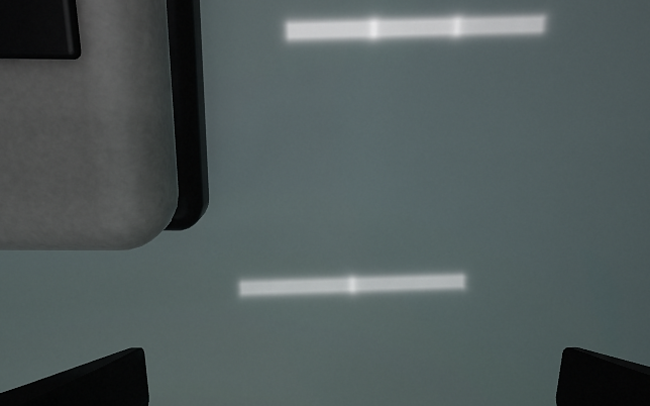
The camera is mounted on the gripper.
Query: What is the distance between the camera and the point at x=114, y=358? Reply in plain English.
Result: Along the camera's viewing axis, the point at x=114, y=358 is 3.3 inches out.
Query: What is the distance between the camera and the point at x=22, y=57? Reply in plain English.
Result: Along the camera's viewing axis, the point at x=22, y=57 is 10.5 inches out.
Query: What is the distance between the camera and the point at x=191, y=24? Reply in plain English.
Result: Along the camera's viewing axis, the point at x=191, y=24 is 14.4 inches out.
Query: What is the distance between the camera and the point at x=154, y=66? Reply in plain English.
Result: Along the camera's viewing axis, the point at x=154, y=66 is 11.9 inches out.
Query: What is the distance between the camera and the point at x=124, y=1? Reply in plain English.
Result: Along the camera's viewing axis, the point at x=124, y=1 is 10.9 inches out.
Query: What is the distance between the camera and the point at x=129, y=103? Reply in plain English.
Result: Along the camera's viewing axis, the point at x=129, y=103 is 11.4 inches out.
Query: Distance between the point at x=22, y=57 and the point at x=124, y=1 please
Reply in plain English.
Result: In the real scene, the point at x=22, y=57 and the point at x=124, y=1 are separated by 2.7 inches, point to point.
